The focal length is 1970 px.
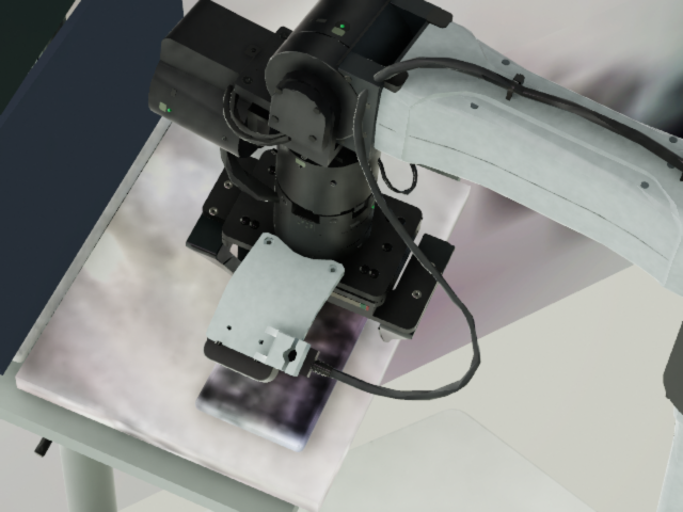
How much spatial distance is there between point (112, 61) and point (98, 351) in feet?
0.615

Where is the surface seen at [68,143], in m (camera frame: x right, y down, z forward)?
(-0.169, -0.070, 1.224)

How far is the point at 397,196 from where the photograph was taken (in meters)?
1.379

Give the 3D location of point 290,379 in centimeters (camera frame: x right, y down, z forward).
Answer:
(-3.3, 7.9, 126.9)

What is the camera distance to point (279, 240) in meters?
1.119

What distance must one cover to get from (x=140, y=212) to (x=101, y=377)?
13.5 centimetres

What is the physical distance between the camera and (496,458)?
4.609 ft

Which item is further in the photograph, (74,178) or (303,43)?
(74,178)

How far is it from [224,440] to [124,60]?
0.829ft

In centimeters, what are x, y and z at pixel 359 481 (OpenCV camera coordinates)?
(1.2, 15.9, 138.9)

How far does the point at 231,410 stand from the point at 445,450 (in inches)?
8.57

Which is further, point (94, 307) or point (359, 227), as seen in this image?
point (94, 307)

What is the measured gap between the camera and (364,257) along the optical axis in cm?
112.6

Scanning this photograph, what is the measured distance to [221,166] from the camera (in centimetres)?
137.6

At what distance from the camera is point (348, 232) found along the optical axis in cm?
109.7

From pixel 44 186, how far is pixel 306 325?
21.2cm

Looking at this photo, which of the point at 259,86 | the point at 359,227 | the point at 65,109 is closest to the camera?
the point at 259,86

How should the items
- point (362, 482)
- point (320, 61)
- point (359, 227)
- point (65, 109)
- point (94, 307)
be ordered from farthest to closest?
point (362, 482) > point (94, 307) > point (65, 109) > point (359, 227) > point (320, 61)

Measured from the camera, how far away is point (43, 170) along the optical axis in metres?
1.197

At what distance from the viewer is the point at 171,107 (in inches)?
42.02

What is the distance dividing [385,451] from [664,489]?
0.347 meters

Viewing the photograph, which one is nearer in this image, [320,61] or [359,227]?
[320,61]

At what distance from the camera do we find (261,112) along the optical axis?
104.3cm
